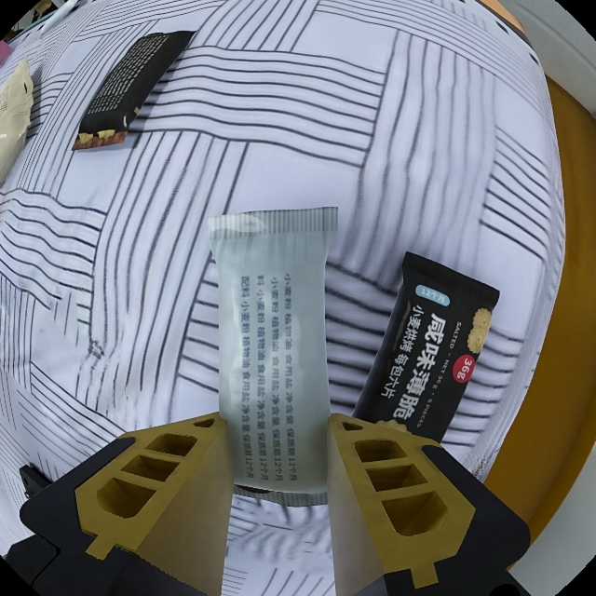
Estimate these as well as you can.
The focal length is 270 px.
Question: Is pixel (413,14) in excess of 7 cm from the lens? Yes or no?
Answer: yes

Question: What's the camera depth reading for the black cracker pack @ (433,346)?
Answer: The depth is 11.1 cm.

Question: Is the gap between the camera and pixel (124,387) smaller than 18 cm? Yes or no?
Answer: yes

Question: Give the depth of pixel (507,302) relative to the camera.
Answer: Looks like 12.2 cm.

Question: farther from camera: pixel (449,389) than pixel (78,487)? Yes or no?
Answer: yes

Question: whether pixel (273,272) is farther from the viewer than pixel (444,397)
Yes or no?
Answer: no

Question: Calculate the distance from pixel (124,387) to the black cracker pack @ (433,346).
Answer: 16.4 cm or so.

